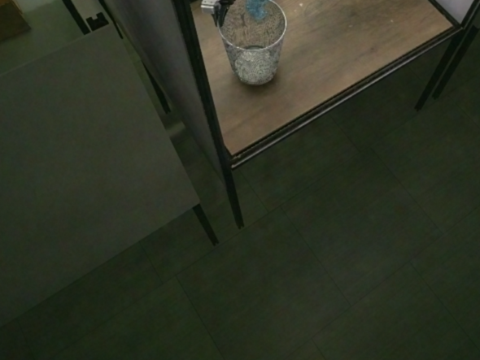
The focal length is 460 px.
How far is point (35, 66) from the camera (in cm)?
76.4
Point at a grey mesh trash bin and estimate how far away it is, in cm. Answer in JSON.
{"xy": [246, 60], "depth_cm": 159.9}
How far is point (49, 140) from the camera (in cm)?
92.6
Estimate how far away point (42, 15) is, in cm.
189.5
